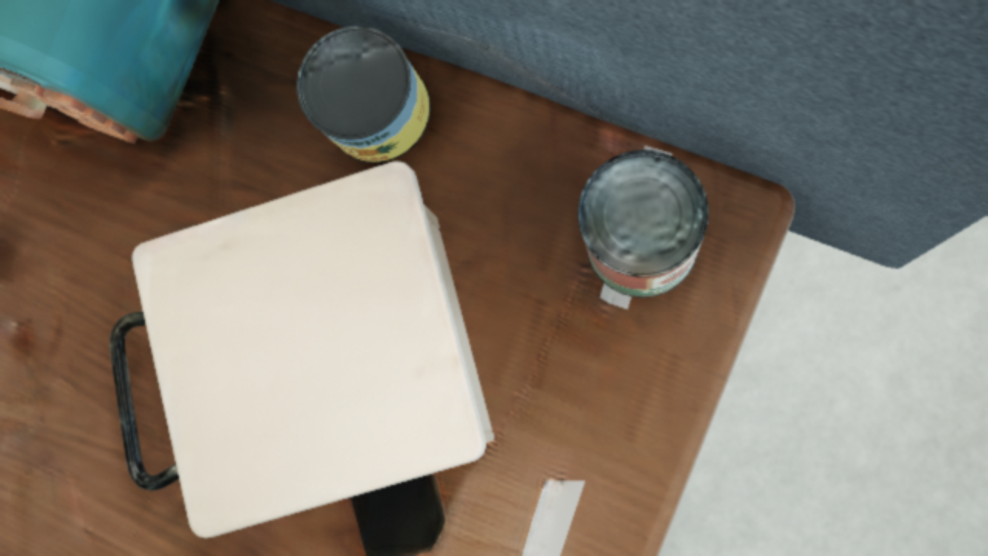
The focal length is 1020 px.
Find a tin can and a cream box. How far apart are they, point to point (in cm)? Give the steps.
Tin can: at (382, 104), depth ≈ 55.3 cm
Cream box: at (311, 314), depth ≈ 49.1 cm
Offset in the image plane ≈ 11.5 cm
Depth offset = 55.3 − 49.1 = 6.2 cm
Total distance = √(offset in the image plane² + depth offset²) = √(11.5² + 6.2²) = 13.1 cm
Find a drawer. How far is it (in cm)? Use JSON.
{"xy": [133, 448], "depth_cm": 56.0}
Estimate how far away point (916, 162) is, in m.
0.45
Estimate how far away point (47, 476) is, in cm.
60.6
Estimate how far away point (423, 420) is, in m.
0.48
